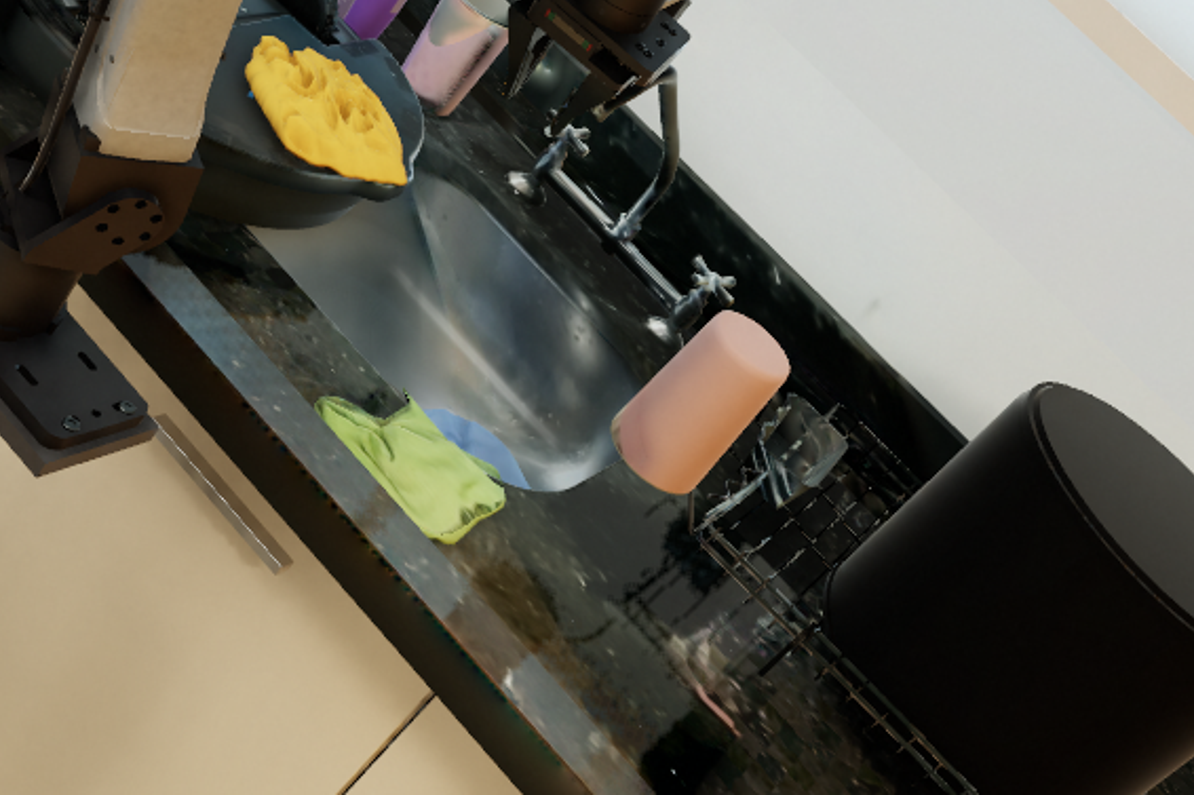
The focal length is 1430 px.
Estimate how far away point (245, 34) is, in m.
1.118
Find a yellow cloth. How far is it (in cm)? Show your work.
Location: (359, 140)
Endpoints: (247, 79), (400, 145)
Size in pixels = √((400 - 247)² + (145 - 79)²) = 167 px
Actual size ≈ 12.5 cm
Depth = focal length · actual size / size in pixels = 1430 · 12.5 / 167 = 107.0 cm
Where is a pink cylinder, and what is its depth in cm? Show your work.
Location: (684, 437)
Endpoints: (635, 473), (768, 333)
Size in pixels = √((768 - 635)² + (473 - 333)²) = 193 px
Actual size ≈ 13.5 cm
Depth = focal length · actual size / size in pixels = 1430 · 13.5 / 193 = 100.0 cm
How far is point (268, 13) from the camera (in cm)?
117.8
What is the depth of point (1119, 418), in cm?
119.6
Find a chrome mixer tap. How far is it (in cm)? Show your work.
Location: (591, 216)
Endpoints: (533, 161), (691, 326)
Size in pixels = √((691 - 533)² + (326 - 161)²) = 228 px
Actual size ≈ 22.5 cm
Depth = focal length · actual size / size in pixels = 1430 · 22.5 / 228 = 141.1 cm
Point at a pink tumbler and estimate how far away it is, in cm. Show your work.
Location: (460, 11)
Endpoints: (423, 29), (488, 66)
Size in pixels = √((488 - 423)² + (66 - 29)²) = 75 px
Actual size ≈ 6.9 cm
Depth = focal length · actual size / size in pixels = 1430 · 6.9 / 75 = 131.6 cm
